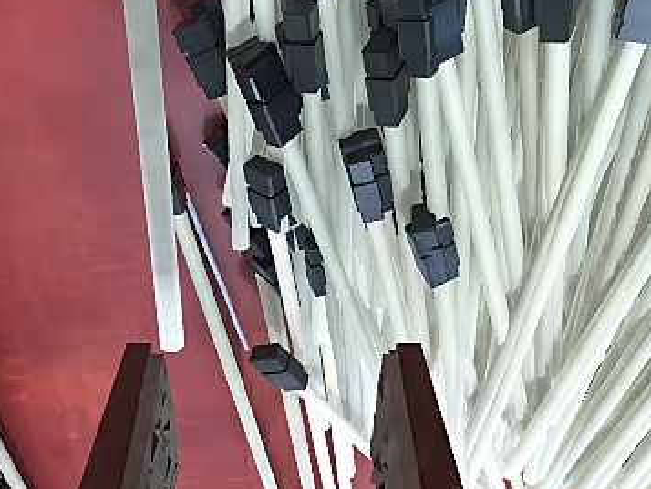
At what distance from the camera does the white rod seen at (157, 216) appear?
about 0.127 metres
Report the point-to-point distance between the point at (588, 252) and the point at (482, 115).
about 0.058 metres
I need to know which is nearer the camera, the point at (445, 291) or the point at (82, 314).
the point at (445, 291)
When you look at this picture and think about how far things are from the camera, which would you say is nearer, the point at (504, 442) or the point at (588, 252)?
the point at (588, 252)
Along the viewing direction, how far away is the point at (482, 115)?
about 0.181 metres
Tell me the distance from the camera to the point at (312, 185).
about 0.197 metres
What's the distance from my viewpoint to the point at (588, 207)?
about 0.195 metres
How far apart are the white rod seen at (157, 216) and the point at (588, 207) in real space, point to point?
about 0.120 metres
